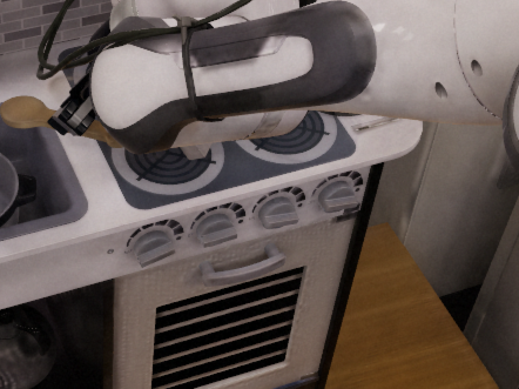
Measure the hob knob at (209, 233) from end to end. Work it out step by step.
Actual size ≈ 4.0 cm
Endpoints: (198, 239), (232, 222)
Apparent size = √((232 − 198)² + (239 − 222)²) = 38 px
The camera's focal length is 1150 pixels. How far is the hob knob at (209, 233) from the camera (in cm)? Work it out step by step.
Distance = focal length × actual size / apparent size = 1150 × 4.0 / 38 = 121.1 cm
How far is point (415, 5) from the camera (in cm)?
67.7
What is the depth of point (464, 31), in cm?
65.1
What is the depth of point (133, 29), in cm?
81.7
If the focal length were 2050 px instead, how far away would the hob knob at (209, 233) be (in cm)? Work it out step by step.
Distance = focal length × actual size / apparent size = 2050 × 4.0 / 38 = 215.8 cm
